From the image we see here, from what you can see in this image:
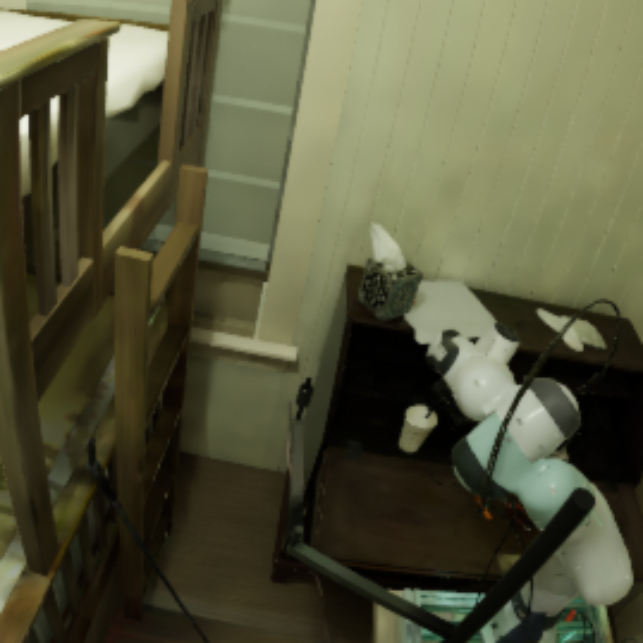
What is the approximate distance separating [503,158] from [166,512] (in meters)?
1.597

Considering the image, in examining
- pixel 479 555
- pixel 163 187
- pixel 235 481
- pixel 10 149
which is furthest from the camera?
pixel 235 481

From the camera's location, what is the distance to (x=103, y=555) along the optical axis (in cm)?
143.9

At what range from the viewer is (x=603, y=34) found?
137.4 cm

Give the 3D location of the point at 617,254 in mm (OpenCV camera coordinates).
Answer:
(966, -190, 1780)

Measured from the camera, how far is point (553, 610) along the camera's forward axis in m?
1.063

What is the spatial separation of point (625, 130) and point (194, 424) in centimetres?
185.0

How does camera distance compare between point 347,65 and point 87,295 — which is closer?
point 87,295

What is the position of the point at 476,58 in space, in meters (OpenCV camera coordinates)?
(0.428, -0.677, 1.441)

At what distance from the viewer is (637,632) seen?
6.345ft

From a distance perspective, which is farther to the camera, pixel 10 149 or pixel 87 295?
pixel 87 295

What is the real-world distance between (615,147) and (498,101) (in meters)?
0.400

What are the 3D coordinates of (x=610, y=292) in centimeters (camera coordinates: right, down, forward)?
(97.9, -7.3, 186.8)

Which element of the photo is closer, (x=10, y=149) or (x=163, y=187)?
(x=10, y=149)

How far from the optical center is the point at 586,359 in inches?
65.46

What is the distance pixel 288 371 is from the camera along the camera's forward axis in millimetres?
2118

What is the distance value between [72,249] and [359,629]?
1.744 meters

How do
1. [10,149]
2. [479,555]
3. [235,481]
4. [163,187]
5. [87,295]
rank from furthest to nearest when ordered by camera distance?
[235,481], [479,555], [163,187], [87,295], [10,149]

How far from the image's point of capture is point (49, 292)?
0.766 m

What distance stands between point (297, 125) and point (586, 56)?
2.738ft

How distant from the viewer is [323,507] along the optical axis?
4.665 feet

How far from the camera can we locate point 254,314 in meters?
2.009

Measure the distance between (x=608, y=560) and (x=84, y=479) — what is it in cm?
103.2
